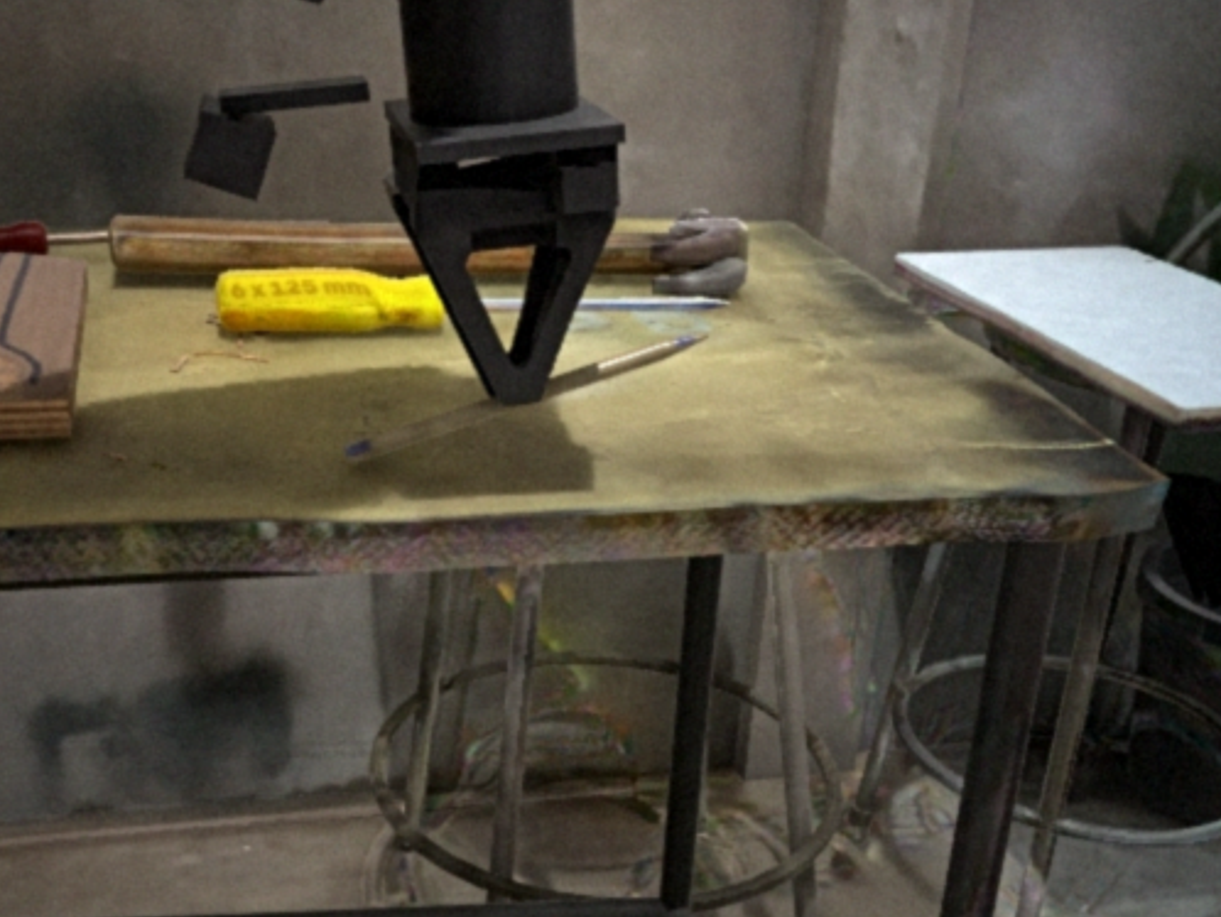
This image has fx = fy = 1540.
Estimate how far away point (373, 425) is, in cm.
59.9
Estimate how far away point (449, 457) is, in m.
0.571
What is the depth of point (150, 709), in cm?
152.0
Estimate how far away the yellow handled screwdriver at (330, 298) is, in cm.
69.3
